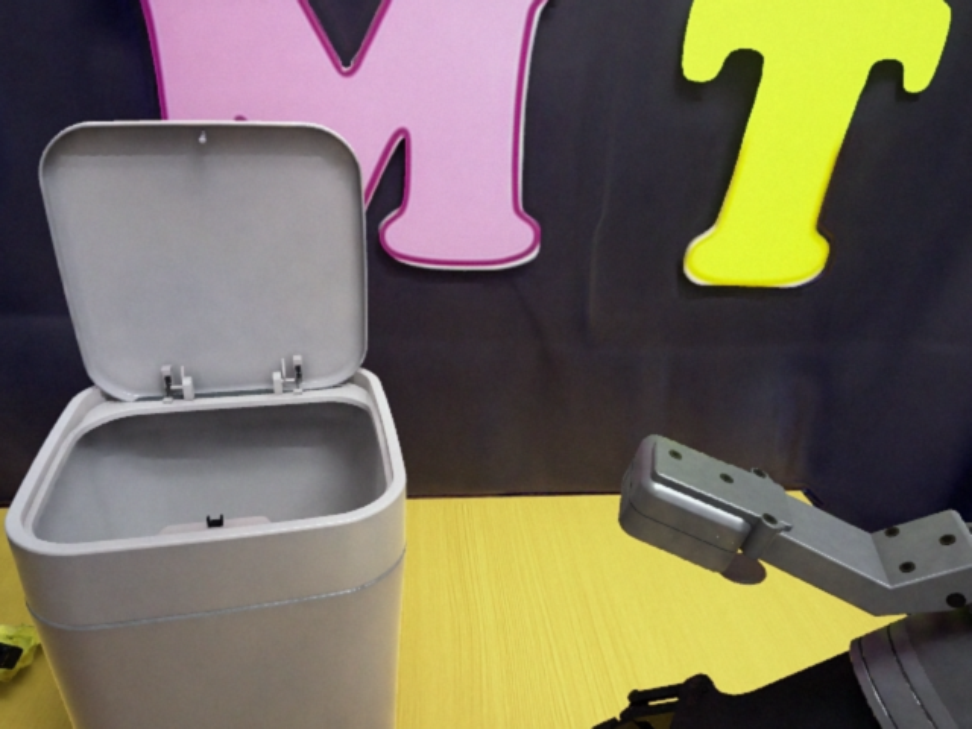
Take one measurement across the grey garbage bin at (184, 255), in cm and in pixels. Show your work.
True span ≈ 22.3 cm
Opposite edges: (54, 424), (393, 424)
Span in pixels = 393 - 54 = 339 px
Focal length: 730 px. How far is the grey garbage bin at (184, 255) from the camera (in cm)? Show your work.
Depth = focal length · true span / span in pixels = 730 · 22.3 / 339 = 48.0 cm
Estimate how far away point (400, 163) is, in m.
0.673
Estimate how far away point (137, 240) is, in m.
0.500
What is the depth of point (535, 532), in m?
0.880
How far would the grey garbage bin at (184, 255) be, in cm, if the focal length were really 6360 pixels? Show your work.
Depth = focal length · true span / span in pixels = 6360 · 22.3 / 339 = 418.4 cm
